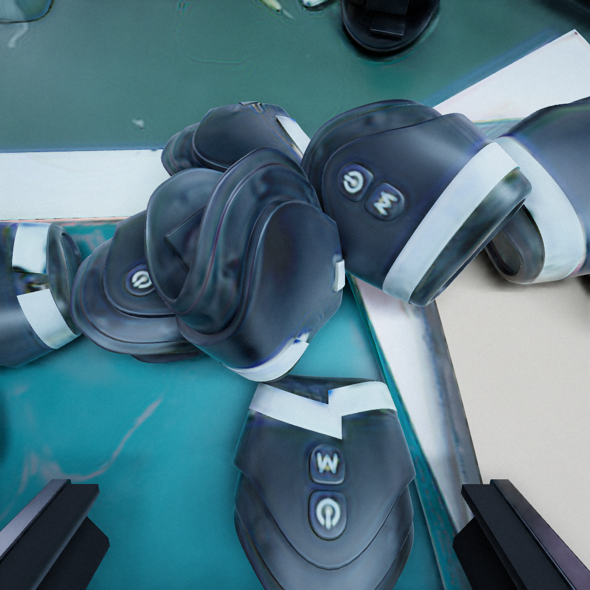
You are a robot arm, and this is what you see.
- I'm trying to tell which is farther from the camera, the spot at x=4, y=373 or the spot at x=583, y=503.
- The spot at x=4, y=373.
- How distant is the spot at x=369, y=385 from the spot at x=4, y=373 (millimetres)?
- About 142 mm.
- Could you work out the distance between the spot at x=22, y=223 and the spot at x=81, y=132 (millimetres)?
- About 79 mm.
